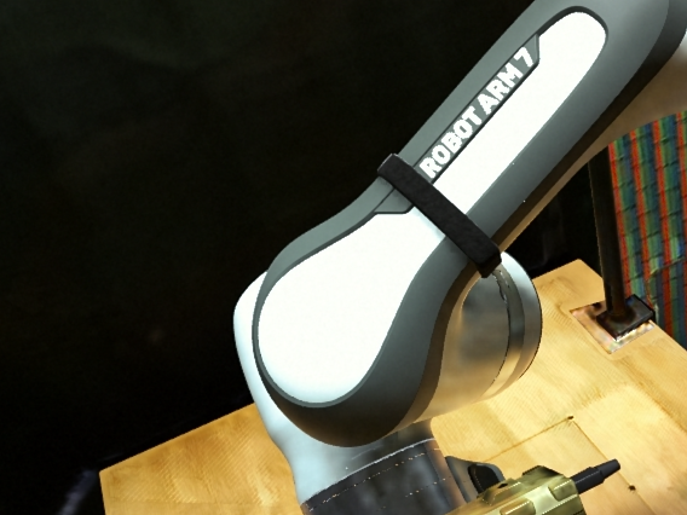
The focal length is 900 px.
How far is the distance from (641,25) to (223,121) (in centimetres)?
56.6

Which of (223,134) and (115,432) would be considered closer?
(223,134)

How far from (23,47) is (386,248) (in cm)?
51.3

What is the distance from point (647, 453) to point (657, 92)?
1.711ft

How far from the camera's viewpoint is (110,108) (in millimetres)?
820

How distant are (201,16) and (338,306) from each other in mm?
504

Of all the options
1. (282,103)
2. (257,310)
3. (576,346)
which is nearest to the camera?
(257,310)

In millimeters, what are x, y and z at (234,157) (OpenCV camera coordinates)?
(-107, -98, 886)

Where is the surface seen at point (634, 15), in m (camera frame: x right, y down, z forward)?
(0.115, -0.096, 0.352)

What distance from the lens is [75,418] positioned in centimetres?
95.4

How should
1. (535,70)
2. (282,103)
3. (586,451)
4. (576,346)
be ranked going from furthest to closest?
(576,346)
(282,103)
(586,451)
(535,70)

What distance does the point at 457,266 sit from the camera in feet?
1.230

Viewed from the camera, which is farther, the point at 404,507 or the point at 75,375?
the point at 75,375

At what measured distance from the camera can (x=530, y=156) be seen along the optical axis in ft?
1.192

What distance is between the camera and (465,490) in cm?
51.3

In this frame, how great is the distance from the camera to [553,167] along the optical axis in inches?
14.29

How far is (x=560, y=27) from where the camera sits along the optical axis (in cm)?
36.7

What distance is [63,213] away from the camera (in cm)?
85.0

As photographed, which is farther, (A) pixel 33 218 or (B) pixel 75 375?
(B) pixel 75 375

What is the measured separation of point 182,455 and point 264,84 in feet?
1.310

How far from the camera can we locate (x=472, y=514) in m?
0.434

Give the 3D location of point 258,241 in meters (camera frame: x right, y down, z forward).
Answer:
(-0.088, -0.017, 0.938)

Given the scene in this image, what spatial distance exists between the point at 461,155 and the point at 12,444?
739 millimetres
